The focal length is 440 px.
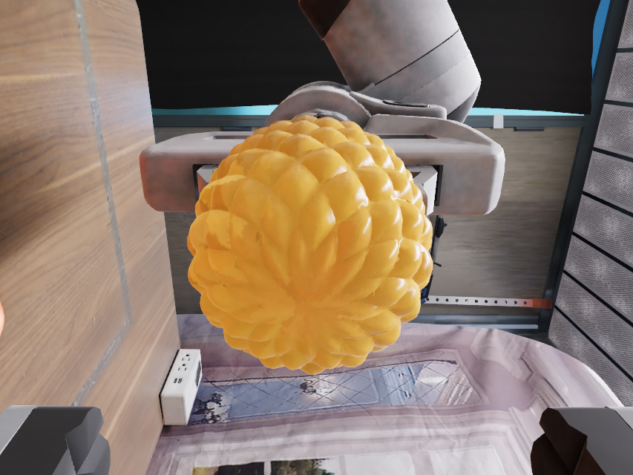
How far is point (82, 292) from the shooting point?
19.90 inches

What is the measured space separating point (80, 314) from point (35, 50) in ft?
0.942

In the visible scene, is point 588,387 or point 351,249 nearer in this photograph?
point 351,249

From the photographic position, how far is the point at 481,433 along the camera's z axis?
77.5 cm

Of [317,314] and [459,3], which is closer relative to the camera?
[317,314]

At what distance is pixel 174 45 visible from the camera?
1.739m

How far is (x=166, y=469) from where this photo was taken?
73.0 centimetres

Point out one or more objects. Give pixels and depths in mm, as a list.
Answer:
- yellow bumpy ornament (292, 194): 119 mm
- white box (180, 370): 843 mm

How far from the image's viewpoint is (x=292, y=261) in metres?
0.120

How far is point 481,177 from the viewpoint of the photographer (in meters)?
0.232

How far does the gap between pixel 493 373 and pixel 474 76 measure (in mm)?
744

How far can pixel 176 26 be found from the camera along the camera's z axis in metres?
1.718

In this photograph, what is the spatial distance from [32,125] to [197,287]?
0.378 metres

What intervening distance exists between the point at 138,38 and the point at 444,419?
33.13 inches

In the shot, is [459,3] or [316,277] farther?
[459,3]

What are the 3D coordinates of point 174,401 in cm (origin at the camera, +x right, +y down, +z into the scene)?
(-25.9, 29.9, 78.4)

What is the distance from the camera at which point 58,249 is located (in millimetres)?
455

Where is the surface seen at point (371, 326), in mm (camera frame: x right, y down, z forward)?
(16, 26, 130)
